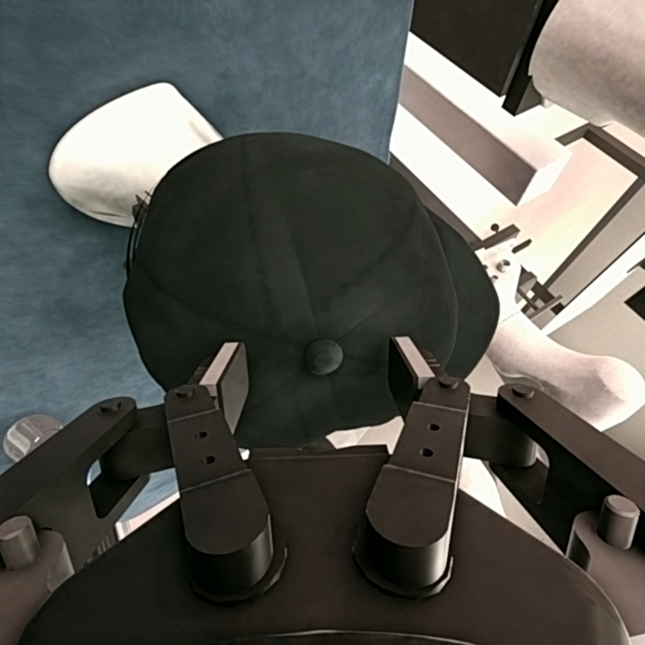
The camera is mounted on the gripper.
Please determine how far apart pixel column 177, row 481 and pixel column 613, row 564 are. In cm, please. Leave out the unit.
7.5

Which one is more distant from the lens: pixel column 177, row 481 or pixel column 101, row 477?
pixel column 101, row 477

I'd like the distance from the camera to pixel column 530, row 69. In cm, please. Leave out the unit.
42.4

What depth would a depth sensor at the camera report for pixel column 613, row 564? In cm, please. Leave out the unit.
6.4

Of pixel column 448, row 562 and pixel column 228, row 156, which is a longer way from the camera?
pixel column 228, row 156

